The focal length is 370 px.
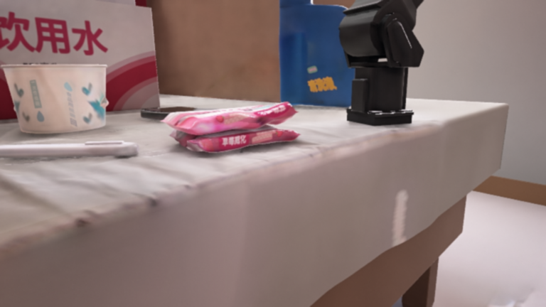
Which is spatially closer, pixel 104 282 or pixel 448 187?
pixel 104 282

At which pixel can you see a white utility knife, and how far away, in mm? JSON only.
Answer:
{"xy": [24, 152], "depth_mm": 292}

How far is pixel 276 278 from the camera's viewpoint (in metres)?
0.30

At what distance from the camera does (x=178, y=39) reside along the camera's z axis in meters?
1.05

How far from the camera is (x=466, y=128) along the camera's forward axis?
1.964ft

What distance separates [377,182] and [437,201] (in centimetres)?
19.6

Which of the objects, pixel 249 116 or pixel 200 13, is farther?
pixel 200 13

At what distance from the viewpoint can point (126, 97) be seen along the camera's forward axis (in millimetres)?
667

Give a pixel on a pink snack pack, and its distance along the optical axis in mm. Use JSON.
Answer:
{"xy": [248, 116], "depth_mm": 325}

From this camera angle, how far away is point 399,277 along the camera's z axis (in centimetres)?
58.5

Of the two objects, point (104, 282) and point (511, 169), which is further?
point (511, 169)

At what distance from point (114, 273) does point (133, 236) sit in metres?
0.02

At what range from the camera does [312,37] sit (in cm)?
67.3

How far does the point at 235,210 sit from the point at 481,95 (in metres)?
1.78

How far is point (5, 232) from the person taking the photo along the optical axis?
159 millimetres

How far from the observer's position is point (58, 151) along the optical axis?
0.29m

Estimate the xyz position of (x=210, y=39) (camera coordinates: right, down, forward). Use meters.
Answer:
(-0.162, -0.296, 0.949)

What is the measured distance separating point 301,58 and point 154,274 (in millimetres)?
550

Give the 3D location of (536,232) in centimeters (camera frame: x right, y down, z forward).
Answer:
(94.8, 28.5, 131.4)
